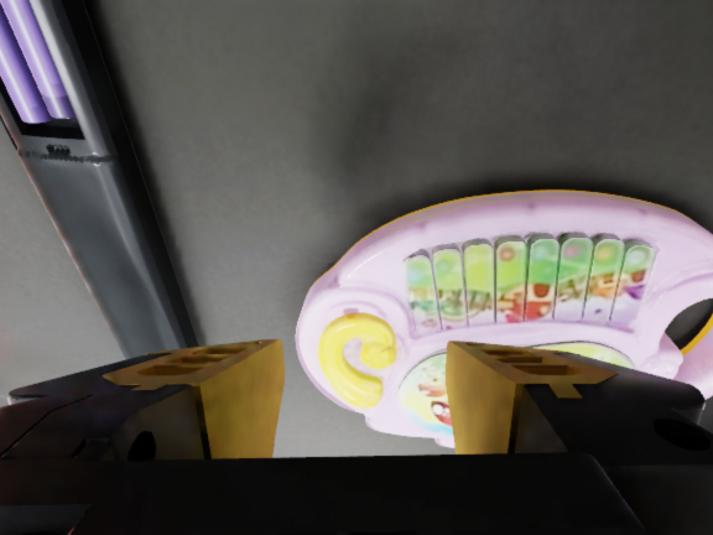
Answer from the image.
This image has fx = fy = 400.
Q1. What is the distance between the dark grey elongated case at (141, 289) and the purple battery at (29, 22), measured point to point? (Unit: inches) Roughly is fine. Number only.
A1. 4

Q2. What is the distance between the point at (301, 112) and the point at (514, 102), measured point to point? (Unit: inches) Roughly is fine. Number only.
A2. 3

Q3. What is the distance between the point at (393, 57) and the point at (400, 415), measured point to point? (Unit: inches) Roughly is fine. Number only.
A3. 6

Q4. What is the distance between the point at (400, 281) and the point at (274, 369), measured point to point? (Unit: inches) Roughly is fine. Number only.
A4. 3

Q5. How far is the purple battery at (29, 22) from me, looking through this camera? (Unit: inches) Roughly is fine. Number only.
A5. 5

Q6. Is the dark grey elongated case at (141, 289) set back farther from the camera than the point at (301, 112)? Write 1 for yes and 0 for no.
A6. 1

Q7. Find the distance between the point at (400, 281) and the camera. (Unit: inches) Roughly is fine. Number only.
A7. 7

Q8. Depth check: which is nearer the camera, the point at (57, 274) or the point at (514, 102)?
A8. point at (514, 102)

